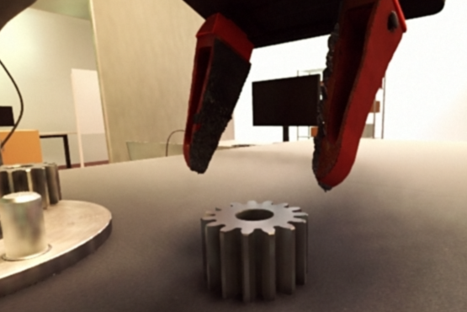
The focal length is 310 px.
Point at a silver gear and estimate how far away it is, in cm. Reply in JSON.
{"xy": [266, 253], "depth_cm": 10.5}
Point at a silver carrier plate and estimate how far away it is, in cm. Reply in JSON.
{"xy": [76, 235], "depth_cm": 15.1}
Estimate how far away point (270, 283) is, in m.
0.106
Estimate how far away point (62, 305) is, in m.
0.108
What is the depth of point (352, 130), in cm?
9.6
